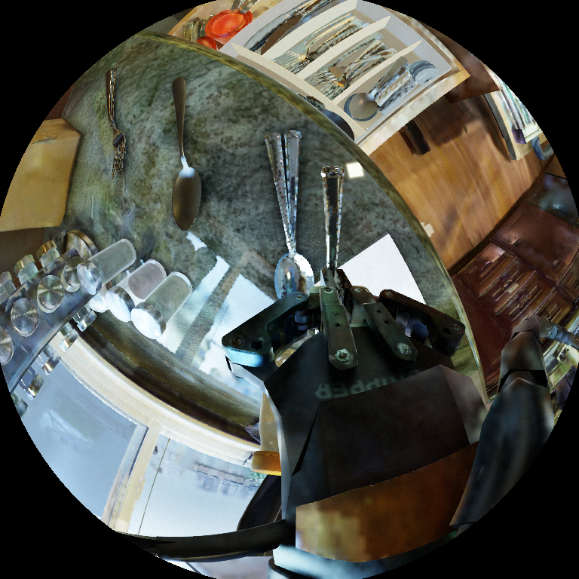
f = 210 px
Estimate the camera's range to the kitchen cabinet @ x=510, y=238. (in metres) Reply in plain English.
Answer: Somewhere near 0.721 m.
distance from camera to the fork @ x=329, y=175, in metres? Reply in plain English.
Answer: Close to 0.128 m.
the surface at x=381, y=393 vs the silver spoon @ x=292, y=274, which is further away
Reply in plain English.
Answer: I think the silver spoon @ x=292, y=274.
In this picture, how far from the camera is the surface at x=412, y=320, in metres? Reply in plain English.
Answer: That's 0.103 m.
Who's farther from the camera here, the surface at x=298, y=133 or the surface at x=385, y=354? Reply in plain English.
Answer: The surface at x=298, y=133 is farther.
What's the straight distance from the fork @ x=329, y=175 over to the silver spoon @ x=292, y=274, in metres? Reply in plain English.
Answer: approx 0.124 m
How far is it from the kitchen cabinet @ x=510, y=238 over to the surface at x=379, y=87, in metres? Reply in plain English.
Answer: The distance is about 1.349 m.
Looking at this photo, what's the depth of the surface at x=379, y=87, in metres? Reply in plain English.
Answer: About 0.189 m from the camera.
